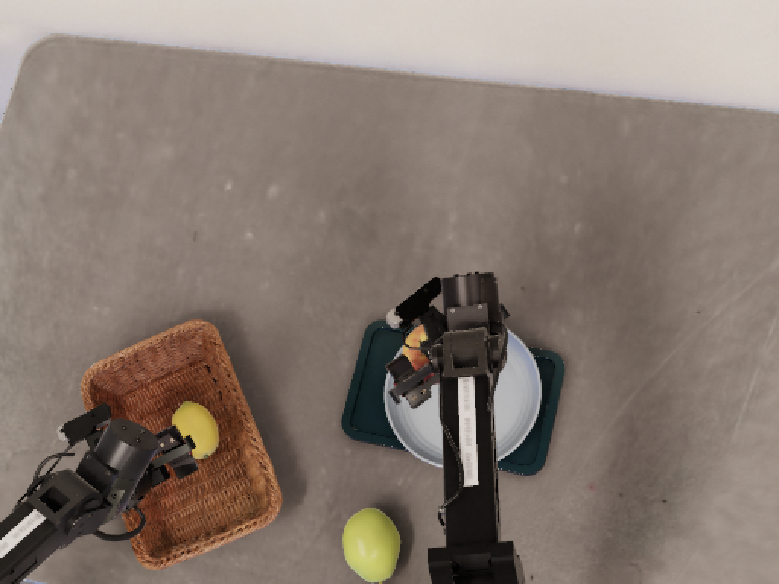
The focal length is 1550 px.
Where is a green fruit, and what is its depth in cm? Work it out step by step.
Pixel: (372, 552)
Edges: (343, 545), (400, 545)
Apparent size = 400 - 343 = 57 px
True size ≈ 6.9 cm
Depth = focal length × true size / apparent size = 1550 × 6.9 / 57 = 187.6 cm
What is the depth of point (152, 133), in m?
2.191
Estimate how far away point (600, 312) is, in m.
1.979
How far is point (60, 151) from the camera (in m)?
2.211
